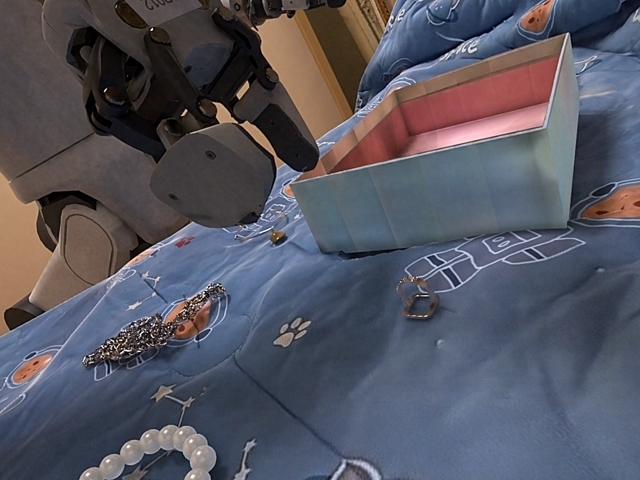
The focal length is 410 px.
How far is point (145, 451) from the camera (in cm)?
17.8
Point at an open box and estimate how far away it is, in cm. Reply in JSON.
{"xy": [511, 176], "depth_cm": 19.5}
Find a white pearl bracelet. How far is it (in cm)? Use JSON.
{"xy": [207, 457], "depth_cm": 15.7}
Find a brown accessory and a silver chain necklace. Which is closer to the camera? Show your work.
Brown accessory: pixel (417, 280), depth ≈ 18.2 cm
Silver chain necklace: pixel (172, 328), depth ≈ 27.1 cm
Depths: 18.2 < 27.1
Closer: brown accessory
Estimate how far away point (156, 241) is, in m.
0.68
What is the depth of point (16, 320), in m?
0.87
